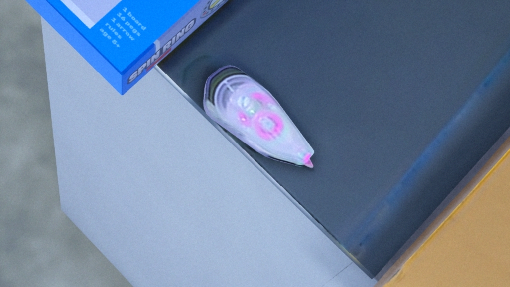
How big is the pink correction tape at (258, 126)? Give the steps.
Physical size ≈ 9.8 cm
Edge pixels: (206, 80), (311, 156)
Size in the image = √((311 − 206)² + (156 − 80)²) = 130 px
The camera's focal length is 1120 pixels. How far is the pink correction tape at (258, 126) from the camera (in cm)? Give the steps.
Depth = focal length × physical size / size in the image = 1120 × 9.8 / 130 = 84.4 cm
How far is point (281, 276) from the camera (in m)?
1.112
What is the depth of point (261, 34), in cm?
88.2
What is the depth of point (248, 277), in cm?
122.4
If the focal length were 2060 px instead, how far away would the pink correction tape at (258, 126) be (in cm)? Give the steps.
Depth = focal length × physical size / size in the image = 2060 × 9.8 / 130 = 155.3 cm
